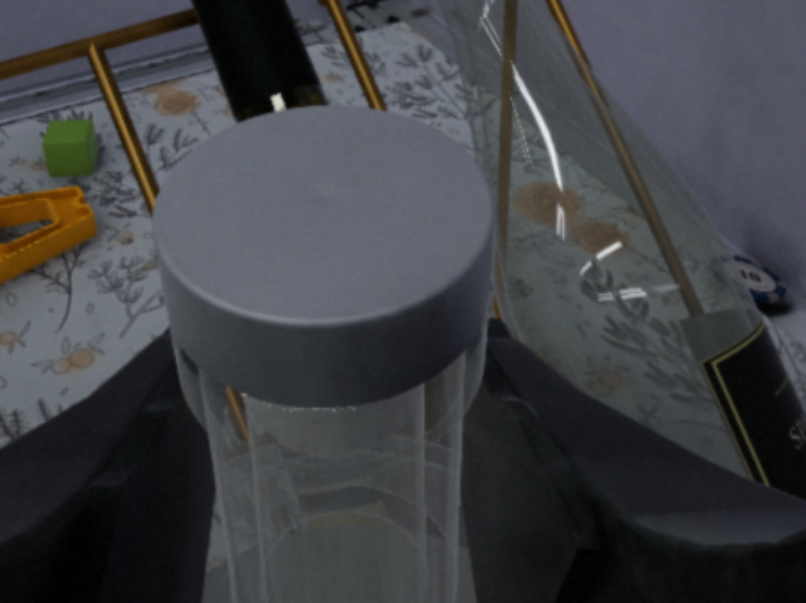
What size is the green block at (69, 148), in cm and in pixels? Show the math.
Actual size ≈ 3.4 cm
Endpoints: (69, 119), (69, 176)
Size in pixels = 176 - 119 = 57 px
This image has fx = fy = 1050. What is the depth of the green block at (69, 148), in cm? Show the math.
Depth = focal length × actual size / size in pixels = 1050 × 3.4 / 57 = 62.6 cm
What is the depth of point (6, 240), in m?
0.584
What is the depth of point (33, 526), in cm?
6.7
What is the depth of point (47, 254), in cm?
56.5
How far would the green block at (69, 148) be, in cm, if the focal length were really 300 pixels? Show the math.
Depth = focal length × actual size / size in pixels = 300 × 3.4 / 57 = 17.9 cm
